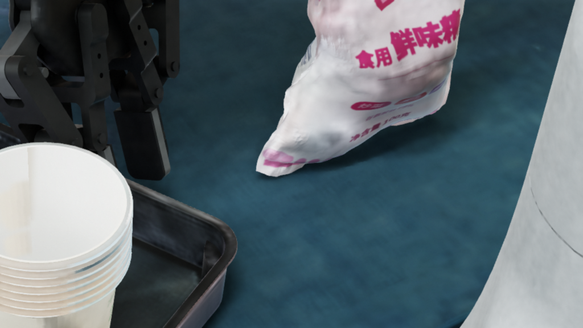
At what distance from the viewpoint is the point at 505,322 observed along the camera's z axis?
56.0cm

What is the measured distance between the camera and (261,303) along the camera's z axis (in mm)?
691

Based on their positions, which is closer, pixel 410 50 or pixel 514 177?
pixel 410 50

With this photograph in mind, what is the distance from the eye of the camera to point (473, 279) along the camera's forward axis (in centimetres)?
71.7

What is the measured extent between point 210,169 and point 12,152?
19.2 cm

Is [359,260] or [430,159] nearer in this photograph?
[359,260]

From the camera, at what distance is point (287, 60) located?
32.96 inches

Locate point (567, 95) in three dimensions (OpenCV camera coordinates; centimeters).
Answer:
(9.9, -2.5, 50.4)

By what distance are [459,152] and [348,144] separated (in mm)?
74

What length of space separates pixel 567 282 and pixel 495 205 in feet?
0.755

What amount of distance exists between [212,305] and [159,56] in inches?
4.99

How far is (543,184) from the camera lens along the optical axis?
53.1 centimetres

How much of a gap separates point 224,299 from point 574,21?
0.262 metres

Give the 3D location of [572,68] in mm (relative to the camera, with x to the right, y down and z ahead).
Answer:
(100, -34, 498)

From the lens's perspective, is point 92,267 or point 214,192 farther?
point 214,192

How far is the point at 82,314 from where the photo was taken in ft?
1.869

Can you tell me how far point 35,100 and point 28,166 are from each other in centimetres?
3.3

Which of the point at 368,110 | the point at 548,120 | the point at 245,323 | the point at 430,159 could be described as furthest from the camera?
the point at 430,159

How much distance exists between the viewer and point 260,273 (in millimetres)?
706

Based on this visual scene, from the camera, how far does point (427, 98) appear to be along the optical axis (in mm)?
752

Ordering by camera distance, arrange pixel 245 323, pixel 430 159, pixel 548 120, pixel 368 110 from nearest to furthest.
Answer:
1. pixel 548 120
2. pixel 245 323
3. pixel 368 110
4. pixel 430 159

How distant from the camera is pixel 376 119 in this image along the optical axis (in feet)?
2.461

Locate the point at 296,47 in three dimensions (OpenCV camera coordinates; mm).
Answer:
(3, -71, 847)
